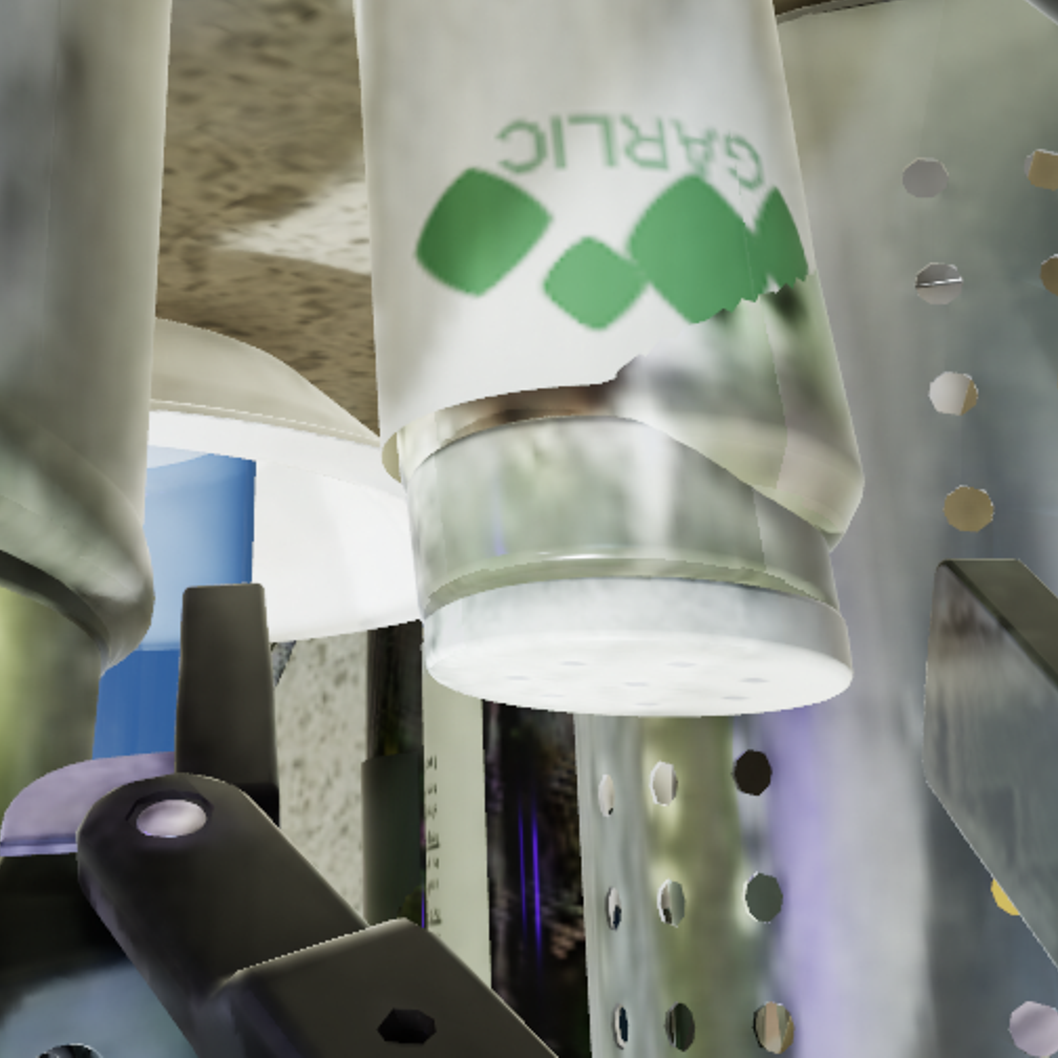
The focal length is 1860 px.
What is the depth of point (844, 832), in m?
0.22
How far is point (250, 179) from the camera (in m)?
0.32
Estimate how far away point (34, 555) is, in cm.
16.6
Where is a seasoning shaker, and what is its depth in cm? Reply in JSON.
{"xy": [517, 160], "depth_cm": 18.2}
